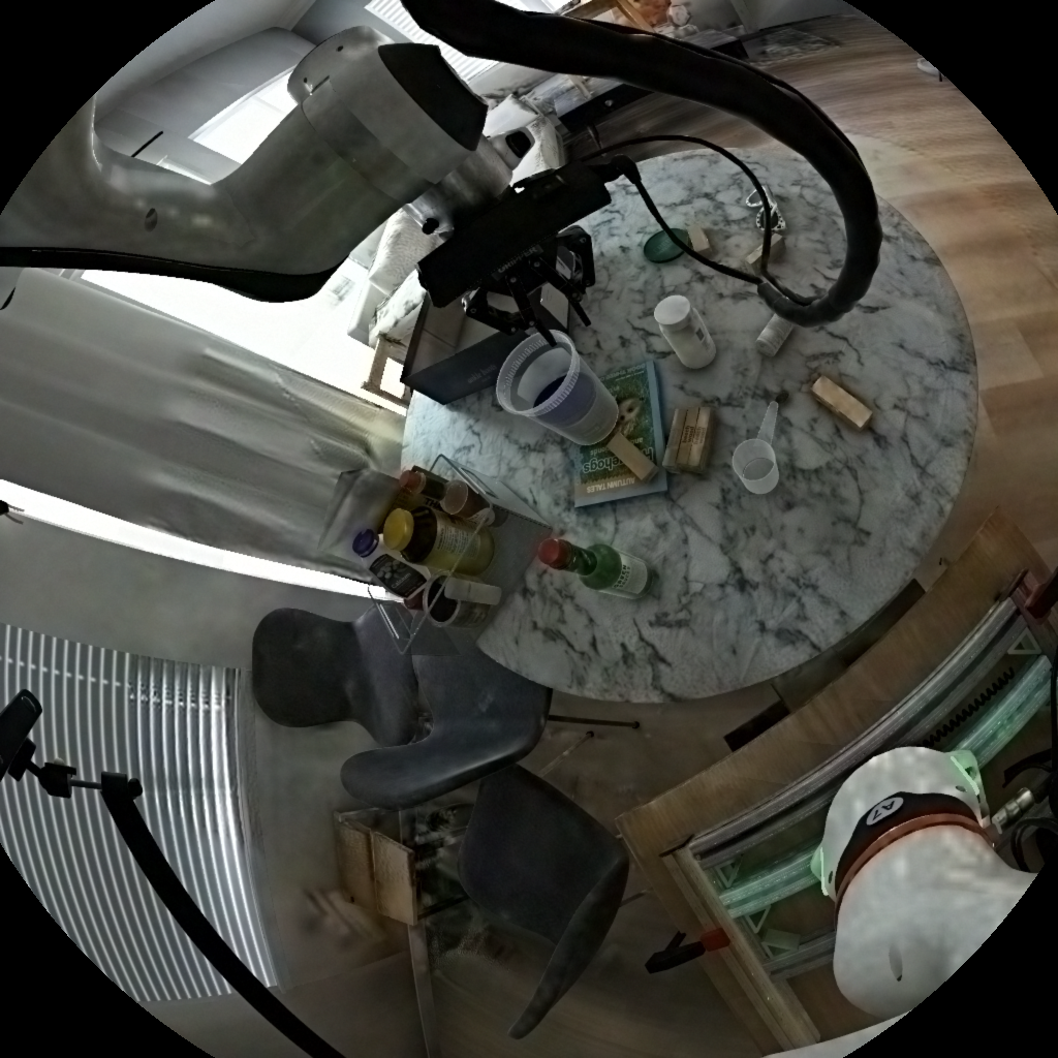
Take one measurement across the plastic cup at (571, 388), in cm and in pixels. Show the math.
Real size ~ 16.1 cm
Opposite edges: (506, 358), (617, 410)
Apparent size = sqrt((617 - 506)**2 + (410 - 358)**2) = 123 px
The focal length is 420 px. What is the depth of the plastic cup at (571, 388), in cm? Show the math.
Depth = focal length * real size / apparent size = 420 * 16.1 / 123 = 55.0 cm
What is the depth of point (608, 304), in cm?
62.2
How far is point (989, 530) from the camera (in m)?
0.254
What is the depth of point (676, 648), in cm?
44.1
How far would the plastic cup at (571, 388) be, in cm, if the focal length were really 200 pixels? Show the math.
Depth = focal length * real size / apparent size = 200 * 16.1 / 123 = 26.2 cm
